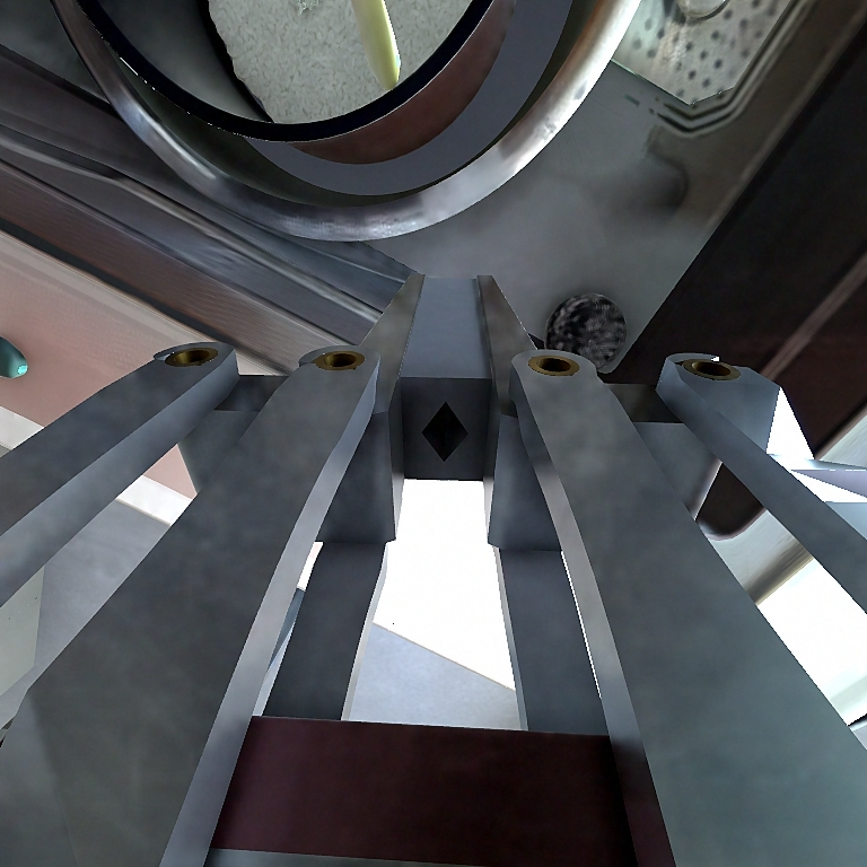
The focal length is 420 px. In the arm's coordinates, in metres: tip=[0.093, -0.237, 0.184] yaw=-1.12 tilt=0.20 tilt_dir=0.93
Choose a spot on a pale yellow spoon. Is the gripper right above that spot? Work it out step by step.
Pale yellow spoon: pixel (384, 45)
Going straight down, the gripper lands at: (481, 275)
Gap right in the picture ~ -0.041 m
Gap up in the picture ~ 0.096 m
Picture right, in the arm's axes = (cos(yaw), sin(yaw)) = (cos(-1.12), sin(-1.12)) = (0.436, -0.900)
Picture up, in the arm's axes = (-sin(yaw), cos(yaw)) = (0.900, 0.436)
Move = gap right * picture right + gap up * picture up = -0.041 * (0.436, -0.900) + 0.096 * (0.900, 0.436) = (0.069, 0.079) m
New position = tip + move = (0.093, -0.237) + (0.069, 0.079) = (0.162, -0.158) m
Distance to move = sqrt(0.069**2 + 0.079**2) = 0.105 m
Lined up (within 0.02 m)? 0.105 >= 0.02, so no
